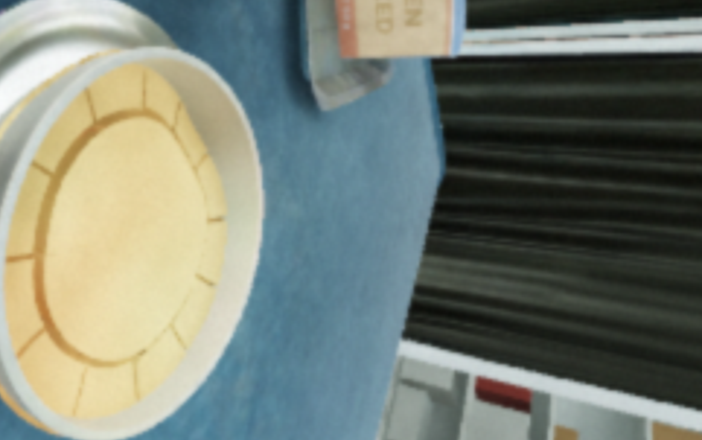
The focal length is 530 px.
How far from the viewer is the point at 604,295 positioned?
32.33 inches

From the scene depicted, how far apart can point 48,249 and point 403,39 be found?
31.4 centimetres

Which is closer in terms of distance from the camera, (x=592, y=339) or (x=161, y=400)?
(x=161, y=400)

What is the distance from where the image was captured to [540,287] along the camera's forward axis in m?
0.849

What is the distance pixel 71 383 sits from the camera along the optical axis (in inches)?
5.76

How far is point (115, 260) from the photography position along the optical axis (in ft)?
0.533

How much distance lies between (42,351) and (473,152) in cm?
78.9

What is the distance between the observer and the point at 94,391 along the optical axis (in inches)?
6.10

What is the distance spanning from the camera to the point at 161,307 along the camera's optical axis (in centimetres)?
18.5

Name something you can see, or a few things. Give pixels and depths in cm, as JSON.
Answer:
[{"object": "bowl", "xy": [7, 161], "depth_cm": 11.1}]

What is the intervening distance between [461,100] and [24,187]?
2.641ft

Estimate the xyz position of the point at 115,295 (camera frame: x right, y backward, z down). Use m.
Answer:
(-0.075, -0.163, 0.024)

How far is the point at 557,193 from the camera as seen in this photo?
2.716ft

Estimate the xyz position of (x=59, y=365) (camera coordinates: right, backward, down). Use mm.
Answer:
(-81, -143, 40)

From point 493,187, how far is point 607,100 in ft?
0.639

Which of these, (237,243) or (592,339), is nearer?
(237,243)

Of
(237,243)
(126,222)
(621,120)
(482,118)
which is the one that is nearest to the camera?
(126,222)

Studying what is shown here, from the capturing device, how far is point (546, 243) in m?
0.839
